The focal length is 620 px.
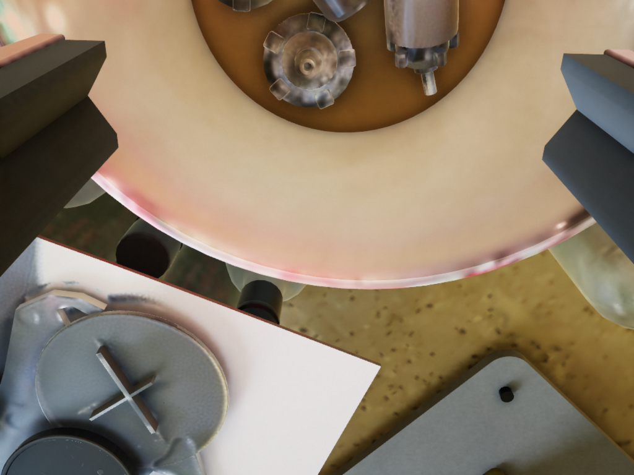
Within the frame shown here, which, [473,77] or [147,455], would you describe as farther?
[147,455]

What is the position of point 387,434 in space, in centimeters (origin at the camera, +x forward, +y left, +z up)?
(78.6, -9.0, -25.1)

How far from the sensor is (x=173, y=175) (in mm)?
177

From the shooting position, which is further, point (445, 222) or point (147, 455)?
point (147, 455)

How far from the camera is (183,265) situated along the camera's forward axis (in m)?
0.541

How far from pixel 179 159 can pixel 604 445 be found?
2.493 feet

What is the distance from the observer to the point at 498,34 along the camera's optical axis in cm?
26.1

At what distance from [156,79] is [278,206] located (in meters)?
0.063

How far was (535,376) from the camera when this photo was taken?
0.732 meters

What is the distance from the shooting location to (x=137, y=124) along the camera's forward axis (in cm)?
18.2

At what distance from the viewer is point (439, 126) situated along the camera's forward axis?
0.835 feet

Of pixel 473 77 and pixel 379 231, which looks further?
pixel 473 77

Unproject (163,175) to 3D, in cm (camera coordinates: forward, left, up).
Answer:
(17.4, 4.3, 1.8)

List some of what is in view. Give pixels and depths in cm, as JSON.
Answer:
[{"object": "round notched metal disc", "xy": [304, 69], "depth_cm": 23.8}]

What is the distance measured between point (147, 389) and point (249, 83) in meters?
0.162

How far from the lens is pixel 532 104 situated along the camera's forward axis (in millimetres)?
210

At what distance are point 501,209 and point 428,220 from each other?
0.022 metres

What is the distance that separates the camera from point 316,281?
0.162 m
